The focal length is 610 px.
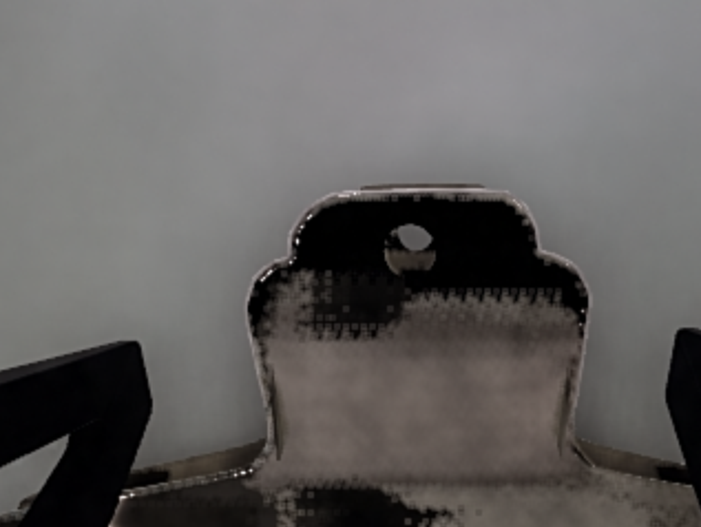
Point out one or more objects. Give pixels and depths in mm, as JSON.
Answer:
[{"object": "silver metal clip", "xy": [436, 415], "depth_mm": 111}]

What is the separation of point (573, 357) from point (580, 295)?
0.012 metres

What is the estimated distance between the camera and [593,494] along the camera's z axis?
0.115 meters

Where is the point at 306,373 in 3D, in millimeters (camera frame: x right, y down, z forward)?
(-7, 19, 109)

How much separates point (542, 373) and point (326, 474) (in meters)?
0.047

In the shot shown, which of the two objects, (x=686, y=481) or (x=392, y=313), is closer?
(x=392, y=313)

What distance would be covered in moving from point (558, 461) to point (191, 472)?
0.079 metres

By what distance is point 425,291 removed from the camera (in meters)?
0.099

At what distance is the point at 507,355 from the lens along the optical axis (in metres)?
0.103

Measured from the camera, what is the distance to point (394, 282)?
9.9 centimetres

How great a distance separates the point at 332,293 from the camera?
101mm

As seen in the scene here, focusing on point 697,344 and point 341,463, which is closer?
point 697,344

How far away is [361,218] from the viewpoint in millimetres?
95

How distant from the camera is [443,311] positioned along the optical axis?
100 millimetres

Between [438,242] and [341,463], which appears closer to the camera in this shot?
[438,242]

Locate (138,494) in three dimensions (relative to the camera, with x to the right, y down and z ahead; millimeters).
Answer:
(-41, 46, 127)

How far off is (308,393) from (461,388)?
27 millimetres

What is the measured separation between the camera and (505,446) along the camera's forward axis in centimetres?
11.3
